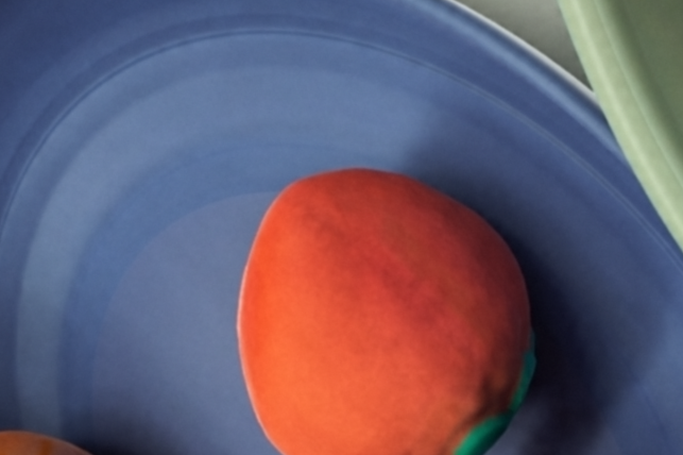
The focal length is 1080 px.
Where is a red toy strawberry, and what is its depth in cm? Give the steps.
Pixel: (378, 268)
Edges: (238, 312), (534, 351)
Size in pixels = sqrt((534 - 238)**2 + (351 - 312)**2) = 299 px
Real size ~ 4.7 cm
Distance from the camera = focal length * real size / size in pixels = 1080 * 4.7 / 299 = 17.0 cm
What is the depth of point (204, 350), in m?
0.242
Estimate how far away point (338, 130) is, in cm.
20.4
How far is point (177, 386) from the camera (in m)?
0.250
